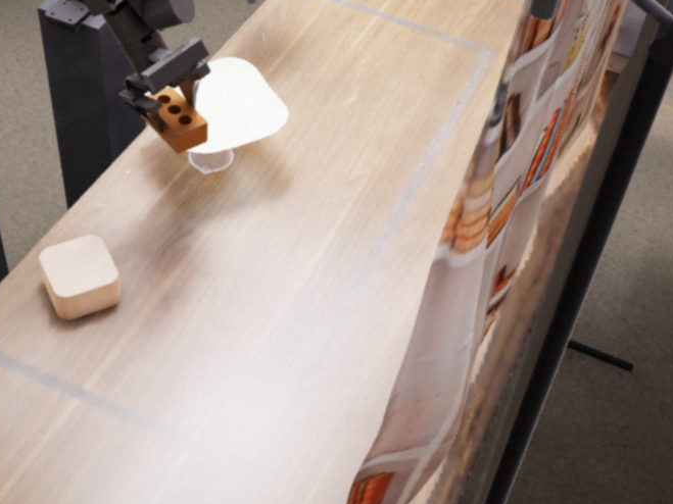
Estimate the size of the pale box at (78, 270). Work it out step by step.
True size ≈ 11.4 cm
Edges: (68, 240), (92, 312)
Size in pixels = √((92 - 68)² + (312 - 240)²) = 76 px
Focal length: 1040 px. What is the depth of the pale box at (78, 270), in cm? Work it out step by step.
Distance from the camera = focal length × true size / size in pixels = 1040 × 11.4 / 76 = 156.0 cm
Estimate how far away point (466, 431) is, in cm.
142.3
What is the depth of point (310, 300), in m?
1.565
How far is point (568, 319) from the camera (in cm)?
95.4
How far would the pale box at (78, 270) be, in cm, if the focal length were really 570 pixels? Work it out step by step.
Distance from the camera = focal length × true size / size in pixels = 570 × 11.4 / 76 = 85.5 cm
